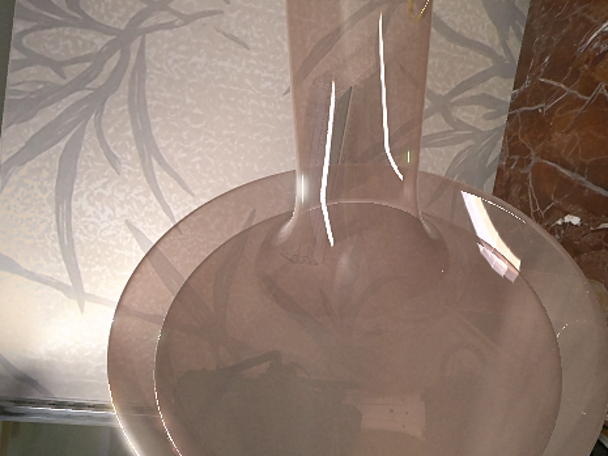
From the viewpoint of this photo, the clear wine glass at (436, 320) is 2.6 centimetres away.
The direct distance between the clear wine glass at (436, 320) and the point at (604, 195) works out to 54.4 centimetres.
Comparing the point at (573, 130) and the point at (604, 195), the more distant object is the point at (573, 130).
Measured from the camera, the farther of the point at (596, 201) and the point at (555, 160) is the point at (555, 160).
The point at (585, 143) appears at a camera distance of 45.5 centimetres.
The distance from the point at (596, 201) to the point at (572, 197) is 4.4 centimetres.
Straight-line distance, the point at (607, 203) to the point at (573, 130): 13.6 centimetres.
